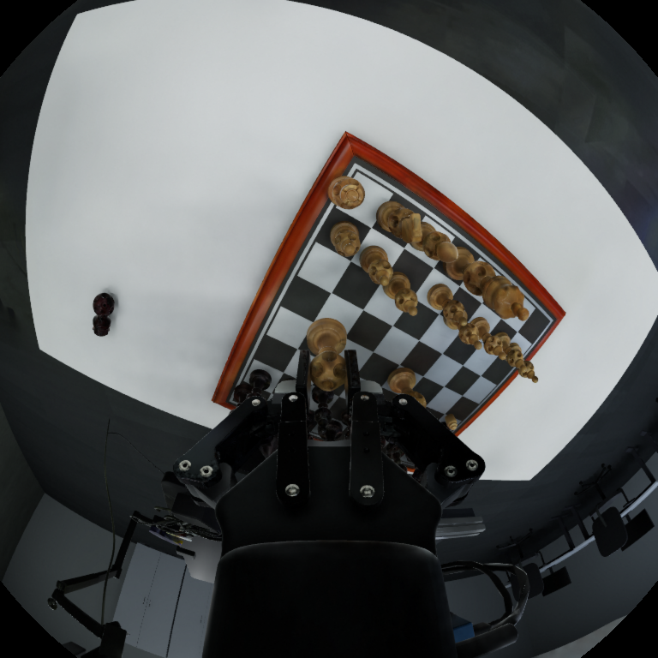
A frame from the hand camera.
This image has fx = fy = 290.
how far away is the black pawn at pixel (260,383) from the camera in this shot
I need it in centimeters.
32.7 cm
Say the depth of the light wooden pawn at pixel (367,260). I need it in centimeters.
26.4 cm
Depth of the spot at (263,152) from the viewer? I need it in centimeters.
23.9 cm
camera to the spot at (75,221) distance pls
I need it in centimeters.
25.5 cm
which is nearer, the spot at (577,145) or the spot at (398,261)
the spot at (398,261)
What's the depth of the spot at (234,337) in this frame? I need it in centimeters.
33.9 cm
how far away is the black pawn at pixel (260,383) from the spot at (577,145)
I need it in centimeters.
153.7 cm
